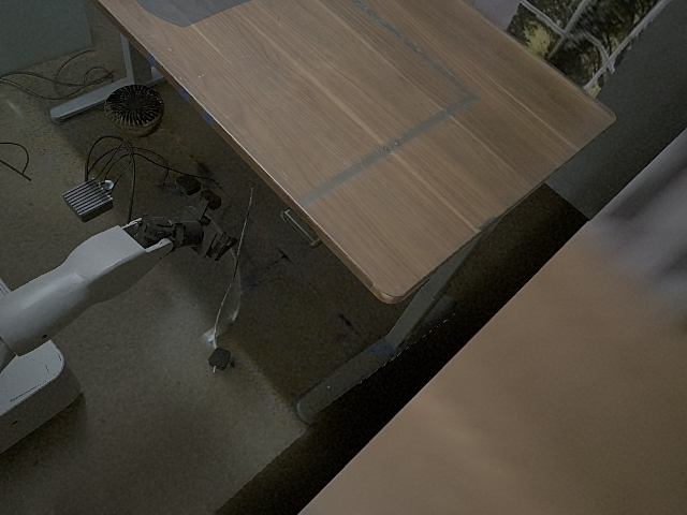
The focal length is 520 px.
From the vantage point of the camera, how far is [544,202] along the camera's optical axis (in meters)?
2.207

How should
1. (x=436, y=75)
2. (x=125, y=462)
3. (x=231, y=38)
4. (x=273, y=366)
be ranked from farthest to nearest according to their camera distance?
(x=273, y=366) > (x=125, y=462) > (x=436, y=75) > (x=231, y=38)

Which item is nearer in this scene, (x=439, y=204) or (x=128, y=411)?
(x=439, y=204)

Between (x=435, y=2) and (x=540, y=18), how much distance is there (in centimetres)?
24.2

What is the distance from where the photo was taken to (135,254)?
99.1 cm

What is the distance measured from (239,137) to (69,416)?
985 millimetres

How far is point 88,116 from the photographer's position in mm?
1938

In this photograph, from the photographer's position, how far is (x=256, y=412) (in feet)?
4.950

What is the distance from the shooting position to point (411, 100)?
1030mm

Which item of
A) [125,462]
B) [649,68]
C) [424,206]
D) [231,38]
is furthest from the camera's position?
[649,68]

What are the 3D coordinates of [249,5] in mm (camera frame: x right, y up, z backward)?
(-193, 517, -1078)

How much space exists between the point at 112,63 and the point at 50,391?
1411 millimetres

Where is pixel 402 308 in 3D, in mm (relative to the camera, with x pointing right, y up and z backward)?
(200, -174, -1792)

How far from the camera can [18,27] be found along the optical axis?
187.4 centimetres

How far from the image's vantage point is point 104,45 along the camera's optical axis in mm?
2144

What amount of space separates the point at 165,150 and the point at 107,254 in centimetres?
105.4

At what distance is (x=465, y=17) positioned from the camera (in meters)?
1.225

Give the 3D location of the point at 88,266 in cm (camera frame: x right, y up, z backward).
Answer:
(-46.5, -1.7, -95.7)

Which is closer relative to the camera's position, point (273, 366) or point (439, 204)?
point (439, 204)

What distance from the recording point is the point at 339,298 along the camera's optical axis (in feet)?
5.775

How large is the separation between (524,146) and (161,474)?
119.7cm

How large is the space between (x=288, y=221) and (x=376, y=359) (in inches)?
35.07

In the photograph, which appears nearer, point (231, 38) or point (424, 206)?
point (424, 206)
